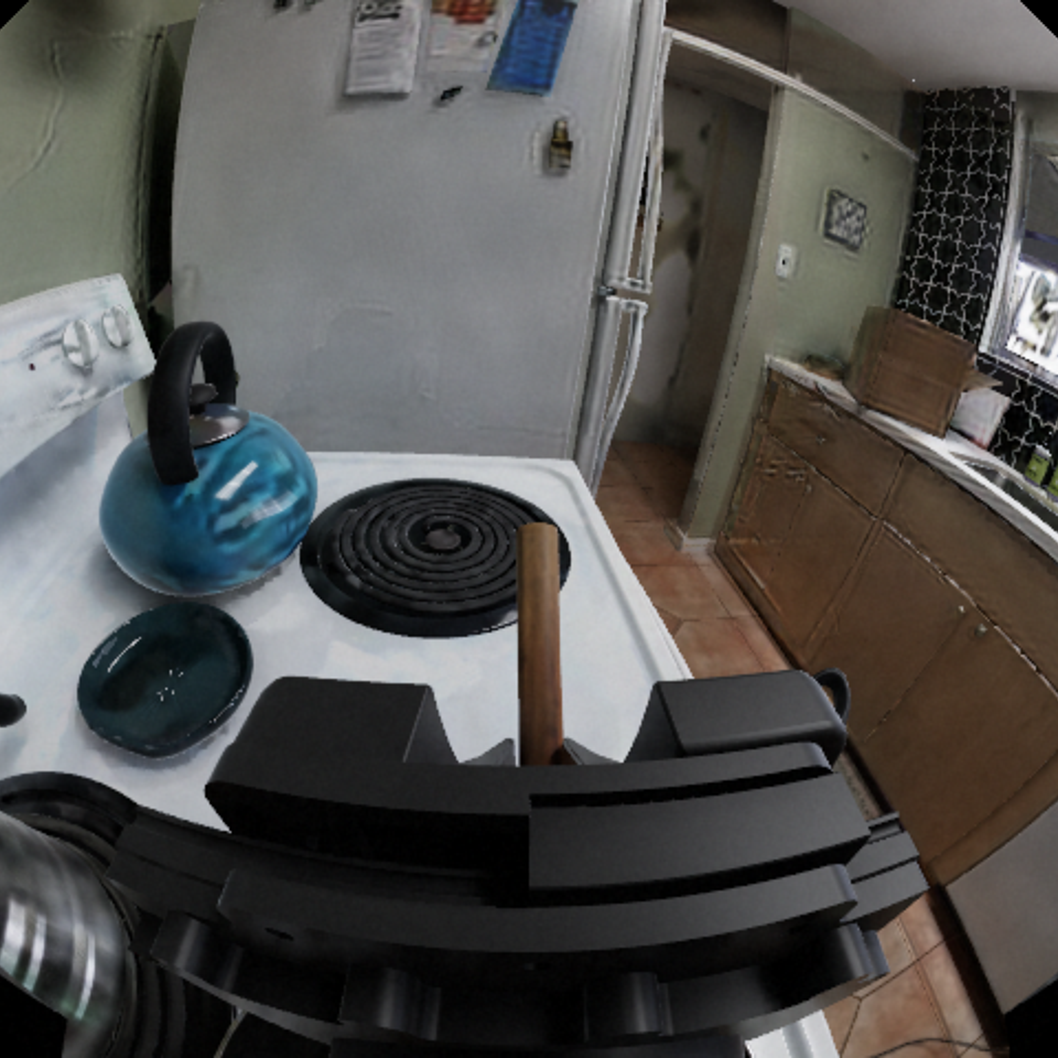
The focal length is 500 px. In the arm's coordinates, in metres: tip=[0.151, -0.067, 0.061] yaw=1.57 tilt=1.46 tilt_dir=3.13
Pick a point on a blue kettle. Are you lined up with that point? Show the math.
Blue kettle: pixel (228, 508)
Spot straight below the gripper: (504, 864)
Gap right in the picture: about -0.210 m
Gap up in the picture: about 0.177 m
Picture right, in the arm's axes = (cos(yaw), sin(yaw)) = (cos(1.57), sin(1.57)) = (0.001, 1.000)
Picture up, in the arm's axes = (-sin(yaw), cos(yaw)) = (-1.000, 0.001)
Move = gap right * picture right + gap up * picture up = -0.210 * (0.001, 1.000) + 0.177 * (-1.000, 0.001) = (-0.177, -0.210) m
Goal = tip + move = (0.151, -0.067) + (-0.177, -0.210) = (-0.026, -0.277) m
Length of the move = sqrt((-0.177)^2 + (-0.210)^2) = 0.275 m
Lined up (within 0.02 m)? 0.275 >= 0.02, so no
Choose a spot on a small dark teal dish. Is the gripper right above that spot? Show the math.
Small dark teal dish: pixel (162, 671)
Spot straight below the gripper: (504, 864)
Gap right in the picture: about -0.240 m
Gap up in the picture: about 0.084 m
Picture right, in the arm's axes = (cos(yaw), sin(yaw)) = (cos(1.57), sin(1.57)) = (0.001, 1.000)
Picture up, in the arm's axes = (-sin(yaw), cos(yaw)) = (-1.000, 0.001)
Move = gap right * picture right + gap up * picture up = -0.240 * (0.001, 1.000) + 0.084 * (-1.000, 0.001) = (-0.084, -0.240) m
Goal = tip + move = (0.151, -0.067) + (-0.084, -0.240) = (0.067, -0.307) m
Length of the move = sqrt((-0.084)^2 + (-0.240)^2) = 0.254 m
Lined up (within 0.02 m)? 0.254 >= 0.02, so no
